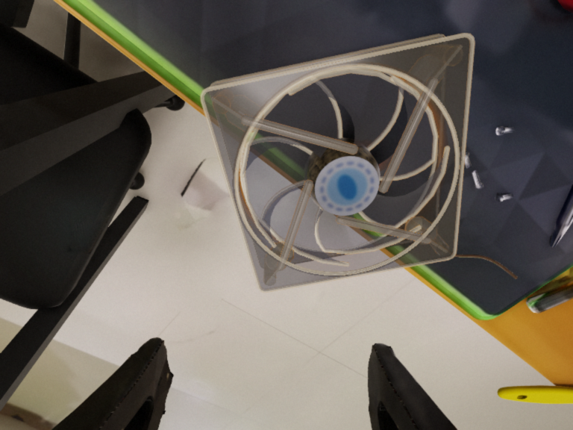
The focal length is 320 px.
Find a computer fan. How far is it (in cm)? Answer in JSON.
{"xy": [290, 184], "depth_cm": 17.3}
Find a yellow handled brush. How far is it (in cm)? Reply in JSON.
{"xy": [546, 397], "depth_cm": 30.6}
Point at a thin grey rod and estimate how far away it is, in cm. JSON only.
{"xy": [561, 220], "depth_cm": 20.9}
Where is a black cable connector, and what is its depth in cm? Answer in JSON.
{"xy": [537, 300], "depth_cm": 23.7}
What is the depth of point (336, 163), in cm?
16.0
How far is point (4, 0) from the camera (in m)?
0.273
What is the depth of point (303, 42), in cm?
15.5
